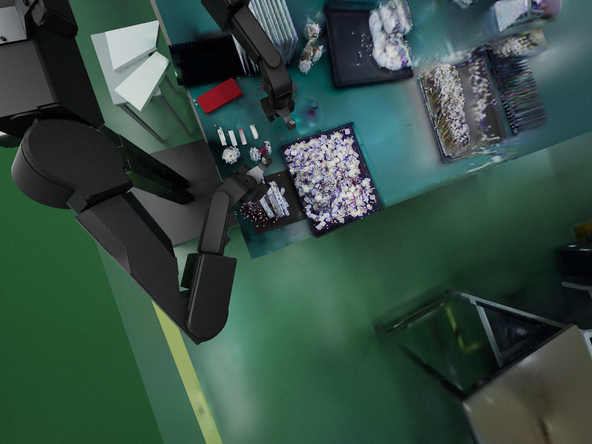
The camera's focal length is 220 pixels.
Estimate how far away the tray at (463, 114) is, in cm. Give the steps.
True span ~ 42.1 cm
Edges: (450, 65), (475, 154)
Apparent span = sqrt((475 - 450)**2 + (154 - 65)**2) = 92 px
Distance = focal length * true span / apparent span = 220 * 42.1 / 92 = 100.7 cm
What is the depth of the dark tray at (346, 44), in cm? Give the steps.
True span ~ 32.8 cm
Edges: (364, 9), (373, 82)
Apparent span = sqrt((373 - 364)**2 + (82 - 9)**2) = 74 px
Distance = focal length * true span / apparent span = 220 * 32.8 / 74 = 97.5 cm
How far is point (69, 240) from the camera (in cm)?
153.9
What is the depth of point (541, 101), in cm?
112.5
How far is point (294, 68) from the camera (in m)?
0.95
